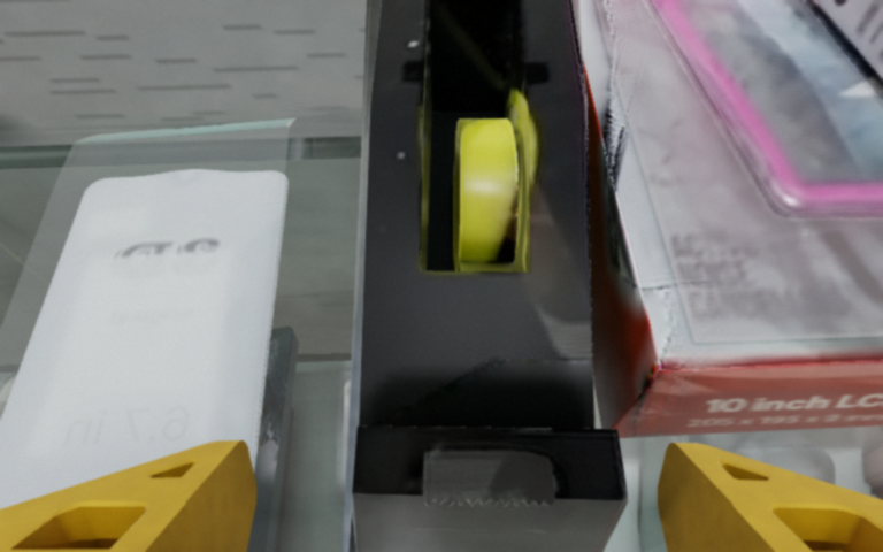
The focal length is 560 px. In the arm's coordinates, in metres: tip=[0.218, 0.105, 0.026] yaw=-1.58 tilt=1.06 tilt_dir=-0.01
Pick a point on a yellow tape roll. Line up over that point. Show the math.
Yellow tape roll: pixel (483, 185)
Where the gripper would land: (452, 519)
Error right in the picture ~ 0.005 m
Error up in the picture ~ 0.056 m
Picture right, in the arm's axes = (cos(yaw), sin(yaw)) = (cos(-1.58), sin(-1.58)) = (-0.009, -1.000)
Picture up, in the arm's axes = (-sin(yaw), cos(yaw)) = (1.000, -0.009)
Move = error right * picture right + error up * picture up = 0.005 * (-0.009, -1.000) + 0.056 * (1.000, -0.009) = (0.056, -0.006) m
Target = tip + move = (0.218, 0.105) + (0.056, -0.006) = (0.274, 0.099) m
Length of the move = sqrt(0.056**2 + (-0.006)**2) = 0.056 m
Lined up before moving (within 0.02 m)? 0.056 >= 0.02, so no
